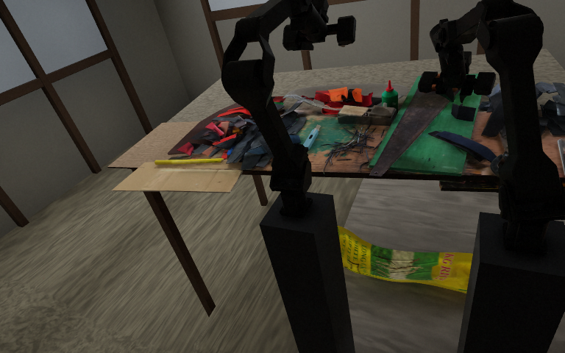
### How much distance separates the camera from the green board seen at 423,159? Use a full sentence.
In camera coordinates, the green board seen at 423,159 has a depth of 893 millimetres.

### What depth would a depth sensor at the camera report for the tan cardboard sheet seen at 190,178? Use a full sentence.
Relative to the camera, the tan cardboard sheet seen at 190,178 sits at a depth of 1067 millimetres.

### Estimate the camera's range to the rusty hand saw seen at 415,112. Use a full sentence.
By my estimate, the rusty hand saw seen at 415,112 is 1104 millimetres from the camera.

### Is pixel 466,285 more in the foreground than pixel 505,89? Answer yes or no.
No

